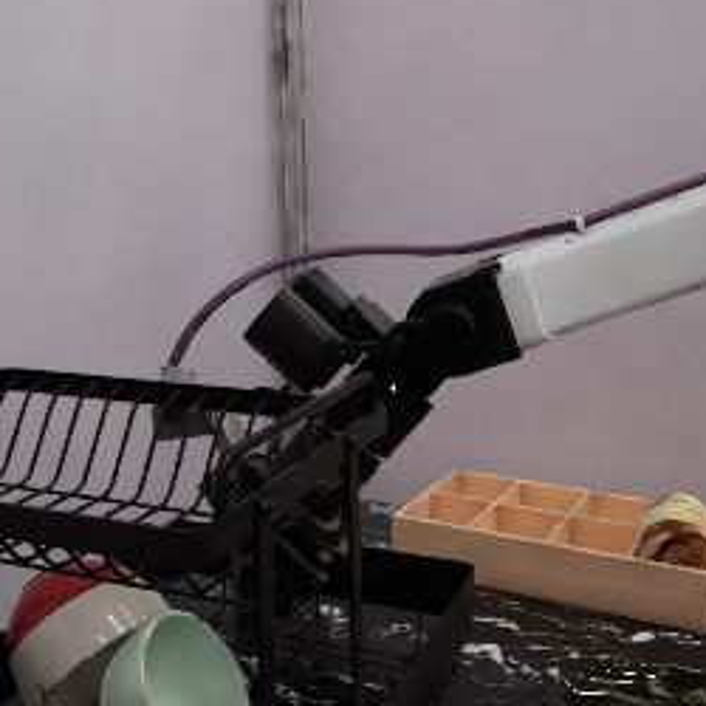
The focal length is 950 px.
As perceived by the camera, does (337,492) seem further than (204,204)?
No

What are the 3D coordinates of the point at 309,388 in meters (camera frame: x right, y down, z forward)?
(-0.028, 0.024, 0.611)

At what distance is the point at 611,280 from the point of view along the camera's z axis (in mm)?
564

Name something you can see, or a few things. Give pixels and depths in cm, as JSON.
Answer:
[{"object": "light wooden compartment box", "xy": [600, 557], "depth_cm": 82.5}]

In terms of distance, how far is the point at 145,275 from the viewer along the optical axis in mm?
943

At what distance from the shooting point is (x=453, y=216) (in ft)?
3.54

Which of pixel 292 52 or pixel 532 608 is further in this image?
pixel 292 52

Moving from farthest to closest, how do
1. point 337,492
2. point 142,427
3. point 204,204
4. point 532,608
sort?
point 204,204
point 142,427
point 532,608
point 337,492

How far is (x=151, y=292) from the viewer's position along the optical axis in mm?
953

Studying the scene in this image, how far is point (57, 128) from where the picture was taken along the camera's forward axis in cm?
82.5

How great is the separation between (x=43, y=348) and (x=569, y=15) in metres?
0.61

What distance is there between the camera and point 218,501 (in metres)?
0.35

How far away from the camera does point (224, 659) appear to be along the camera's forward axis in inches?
24.87

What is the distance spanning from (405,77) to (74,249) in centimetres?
43.3

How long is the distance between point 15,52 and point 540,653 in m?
0.64

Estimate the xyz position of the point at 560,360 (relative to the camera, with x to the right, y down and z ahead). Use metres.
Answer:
(0.230, 0.009, 1.053)

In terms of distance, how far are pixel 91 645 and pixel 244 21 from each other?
0.74m

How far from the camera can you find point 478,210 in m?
1.07
